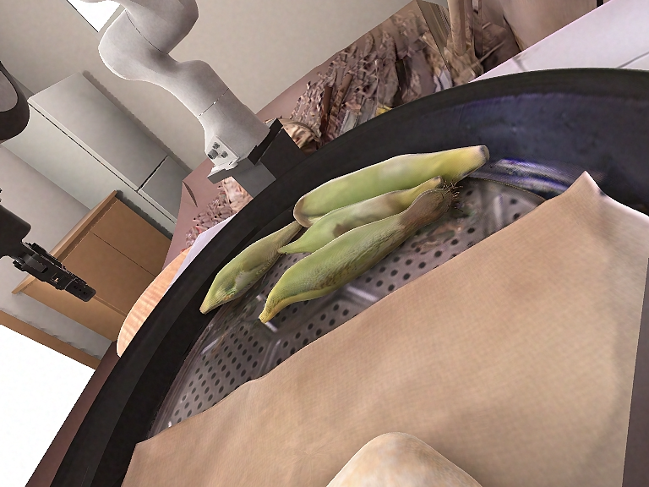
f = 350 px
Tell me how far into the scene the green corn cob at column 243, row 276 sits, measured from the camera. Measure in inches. Around 18.8 inches
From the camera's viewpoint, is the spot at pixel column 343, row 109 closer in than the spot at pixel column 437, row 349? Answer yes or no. No
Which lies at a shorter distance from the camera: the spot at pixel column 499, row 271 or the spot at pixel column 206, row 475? The spot at pixel column 499, row 271
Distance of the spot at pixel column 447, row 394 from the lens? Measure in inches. Around 8.3 inches
